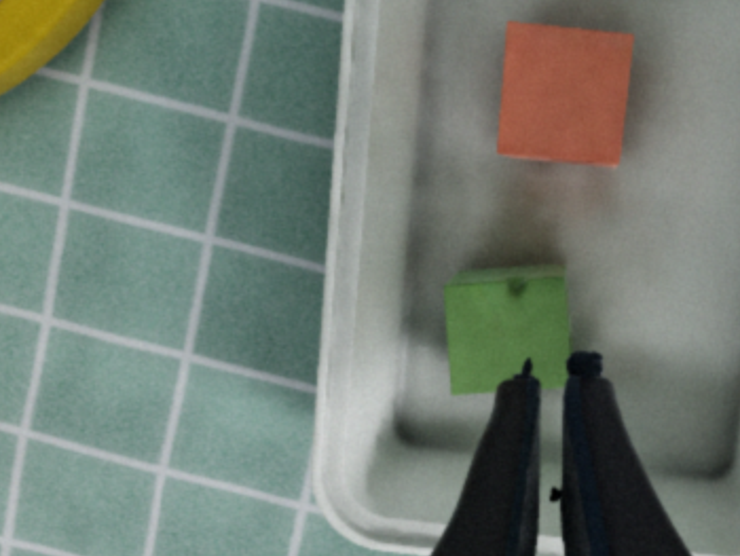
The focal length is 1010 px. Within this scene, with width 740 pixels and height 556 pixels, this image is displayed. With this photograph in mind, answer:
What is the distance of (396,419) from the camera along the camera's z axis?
0.322 m

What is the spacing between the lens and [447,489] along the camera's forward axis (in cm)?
29.1

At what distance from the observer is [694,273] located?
298mm

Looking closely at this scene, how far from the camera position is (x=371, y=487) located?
0.286 m

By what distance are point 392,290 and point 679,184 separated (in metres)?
0.092

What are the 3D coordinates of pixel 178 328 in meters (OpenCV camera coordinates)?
(-0.060, 0.017, 0.339)

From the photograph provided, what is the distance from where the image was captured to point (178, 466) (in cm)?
34.1

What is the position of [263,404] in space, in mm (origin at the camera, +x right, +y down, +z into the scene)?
(-33, 41, 335)

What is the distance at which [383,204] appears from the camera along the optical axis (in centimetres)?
28.3

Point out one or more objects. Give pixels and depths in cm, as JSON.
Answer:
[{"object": "orange pink cube", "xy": [571, 94], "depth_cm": 26.7}]

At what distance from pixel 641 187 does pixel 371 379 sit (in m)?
0.100

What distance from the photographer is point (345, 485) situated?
27.5 centimetres

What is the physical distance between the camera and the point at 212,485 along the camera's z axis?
13.40 inches
